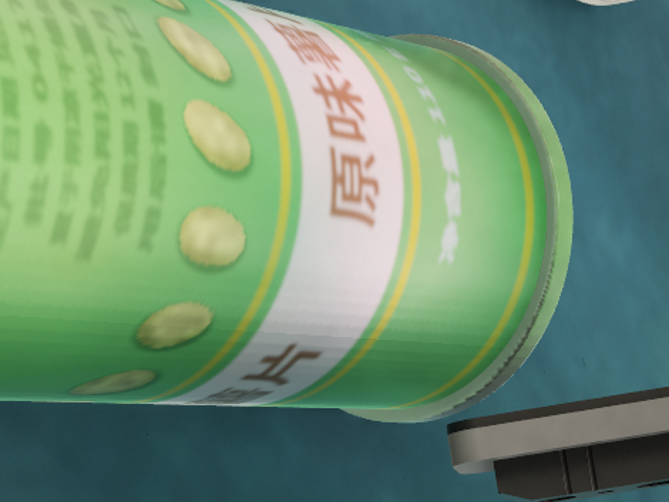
Measured in 3D, the distance from the green chips can at pixel (232, 249) to the surface at (157, 334) is 1.7 cm.
The camera sees the green chips can at pixel (232, 249) at a depth of 32.4 cm.
Going straight from the surface at (23, 132) to the surface at (47, 199) covers 1.0 cm.
Comparing the surface at (23, 132) with the surface at (301, 148), the nearer to the camera is the surface at (23, 132).
From the lens, the surface at (59, 371) is about 31.7 cm away.
